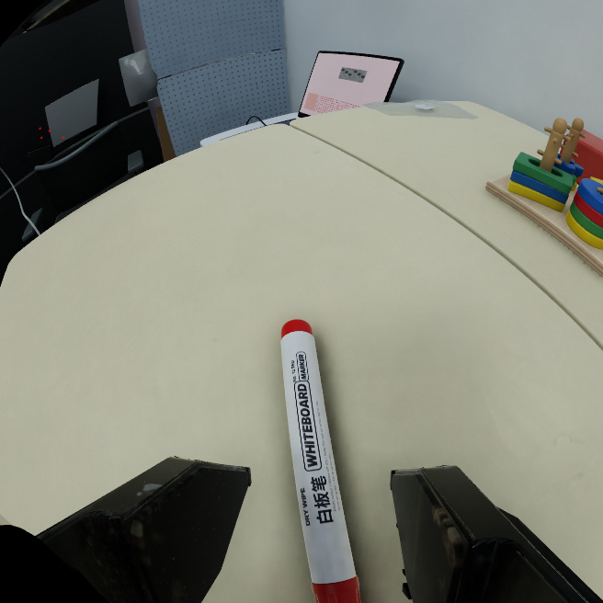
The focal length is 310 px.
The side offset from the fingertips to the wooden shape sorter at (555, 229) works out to 6.5 inches right.
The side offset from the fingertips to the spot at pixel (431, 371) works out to 1.8 inches right.
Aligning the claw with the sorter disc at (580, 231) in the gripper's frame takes 7.1 inches right and 4.7 inches up.
